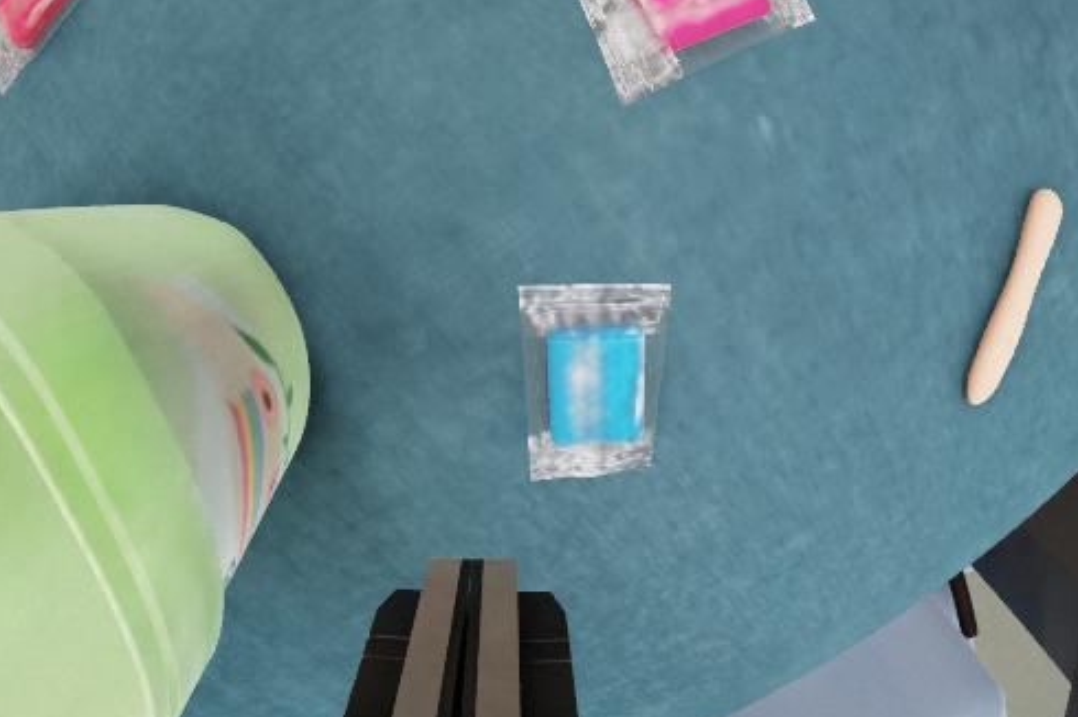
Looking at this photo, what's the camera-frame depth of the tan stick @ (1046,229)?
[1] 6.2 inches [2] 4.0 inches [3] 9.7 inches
[1] 6.2 inches

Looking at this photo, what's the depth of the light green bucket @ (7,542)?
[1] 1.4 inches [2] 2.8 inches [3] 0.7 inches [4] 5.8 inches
[4] 5.8 inches

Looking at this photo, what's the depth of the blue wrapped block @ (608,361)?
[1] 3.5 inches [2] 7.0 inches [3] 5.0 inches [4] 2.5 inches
[2] 7.0 inches

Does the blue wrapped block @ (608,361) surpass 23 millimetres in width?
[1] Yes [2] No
[1] Yes

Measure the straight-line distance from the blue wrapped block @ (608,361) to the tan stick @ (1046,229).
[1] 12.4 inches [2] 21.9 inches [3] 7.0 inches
[3] 7.0 inches

